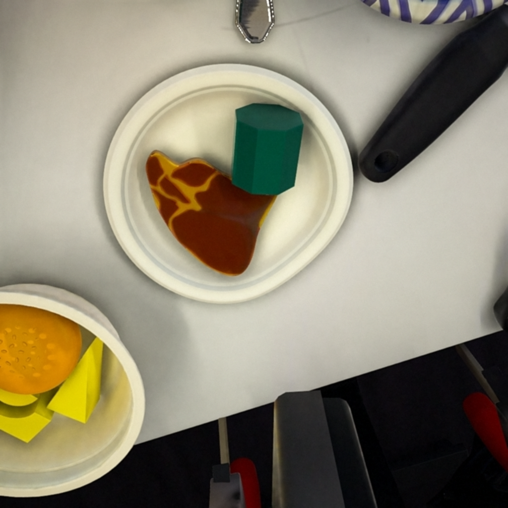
Work out how much the end effector should move sideways and vertically to point at the black handled utensil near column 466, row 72.
A. left: 0.111 m, then down: 0.041 m B. right: 0.111 m, then up: 0.041 m C. left: 0.111 m, then up: 0.041 m D. right: 0.111 m, then down: 0.041 m

B. right: 0.111 m, then up: 0.041 m

how far left-right is the yellow wedge block near column 69, row 404 relative to the hand
A. left: 0.132 m B. right: 0.132 m

A. left: 0.132 m

Give the vertical distance between the gripper's pointing direction and the silver fork in the hand-mounted camera view.
A. down: 0.071 m B. up: 0.071 m

B. up: 0.071 m

Where's the toy steak relative to the claw, left or right?
A. right B. left

B. left

What is the depth gap between the gripper fingertips and the black handled utensil, along the approach direction only?
A. 0.266 m B. 0.384 m

A. 0.266 m

